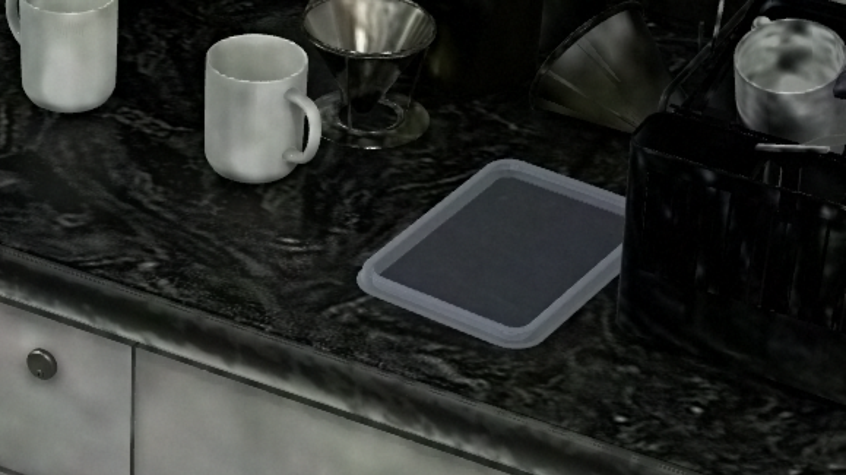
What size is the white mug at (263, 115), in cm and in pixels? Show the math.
True size ≈ 11.4 cm
Endpoints: (263, 35), (263, 182)
Apparent size = 182 − 35 = 147 px
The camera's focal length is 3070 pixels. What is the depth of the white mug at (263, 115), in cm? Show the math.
Distance from the camera = focal length × true size ÷ apparent size = 3070 × 11.4 ÷ 147 = 238.1 cm
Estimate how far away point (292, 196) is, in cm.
233.2
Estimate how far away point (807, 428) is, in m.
2.091
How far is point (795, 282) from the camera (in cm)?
207.1
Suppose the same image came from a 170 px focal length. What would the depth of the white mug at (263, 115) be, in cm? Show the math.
Distance from the camera = focal length × true size ÷ apparent size = 170 × 11.4 ÷ 147 = 13.2 cm
